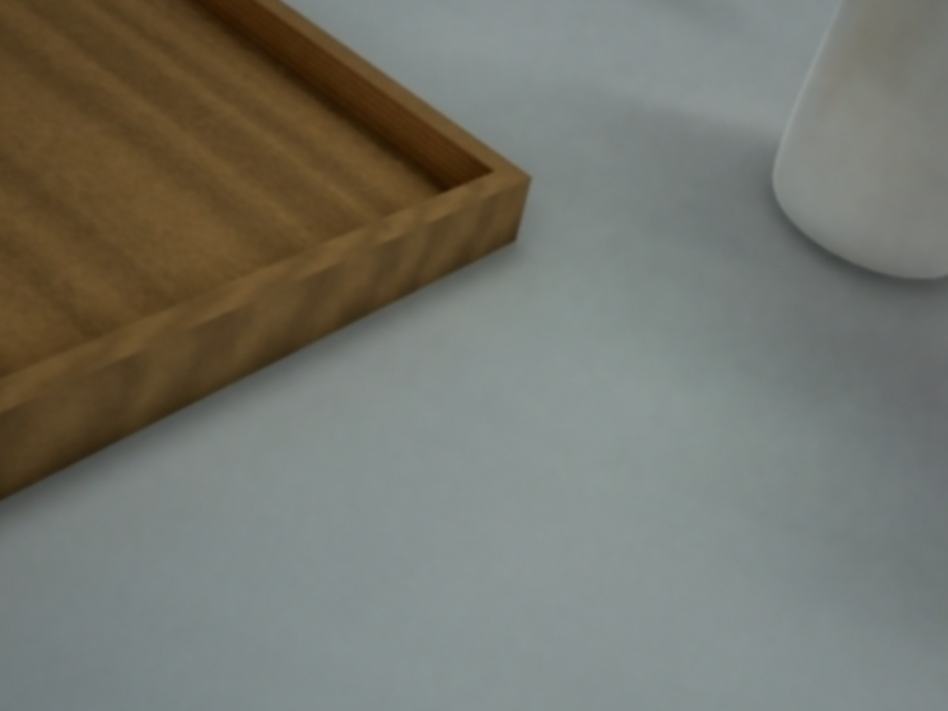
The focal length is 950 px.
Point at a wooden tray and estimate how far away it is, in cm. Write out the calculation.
Location: (289, 26)
Edge pixels: (337, 106), (368, 62)
Size in the image = sqrt((368 - 337)**2 + (106 - 62)**2) = 54 px
True size ~ 1.9 cm
Distance = focal length * true size / size in the image = 950 * 1.9 / 54 = 33.4 cm
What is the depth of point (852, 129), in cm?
32.3
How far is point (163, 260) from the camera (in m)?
0.25
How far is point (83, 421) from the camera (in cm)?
20.3
